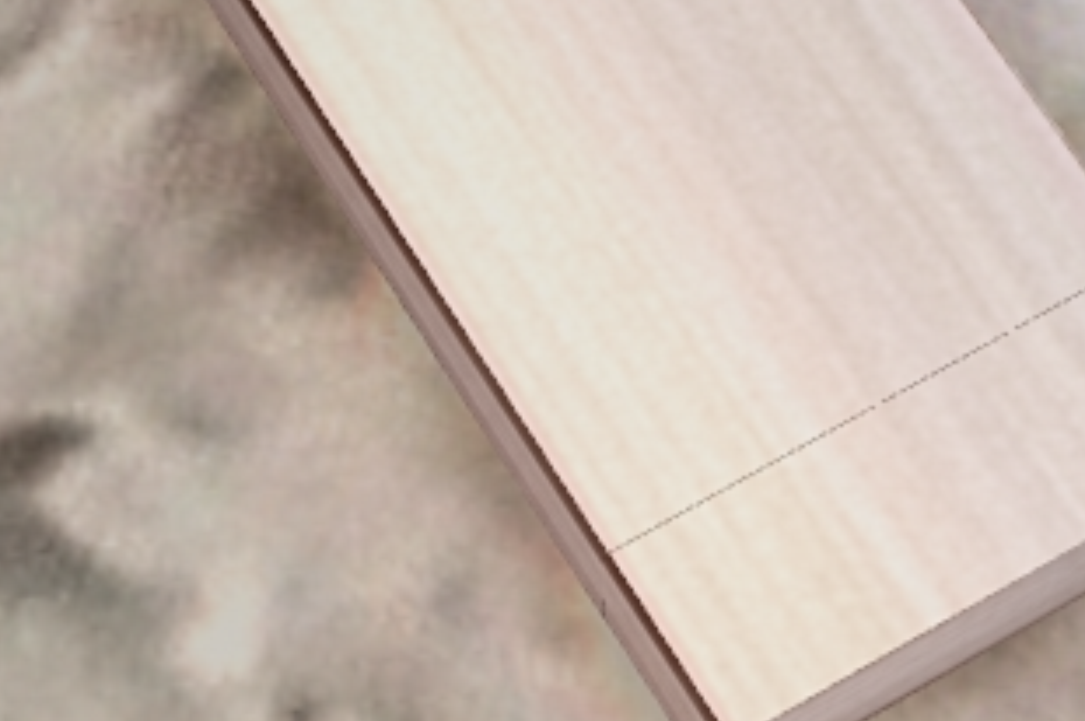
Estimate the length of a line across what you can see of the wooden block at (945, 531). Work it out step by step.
True span: about 3.1 cm
Endpoints: (875, 408), (1007, 639)
Apparent span = sqrt((1007 - 875)^2 + (639 - 408)^2) = 266 px
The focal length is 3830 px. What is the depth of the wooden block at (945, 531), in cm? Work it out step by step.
Depth = focal length * true span / apparent span = 3830 * 3.1 / 266 = 44.6 cm
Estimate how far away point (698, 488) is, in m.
0.422
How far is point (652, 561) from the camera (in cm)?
41.8
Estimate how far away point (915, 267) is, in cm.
43.2
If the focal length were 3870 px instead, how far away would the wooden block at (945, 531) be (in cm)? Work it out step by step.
Depth = focal length * true span / apparent span = 3870 * 3.1 / 266 = 45.1 cm
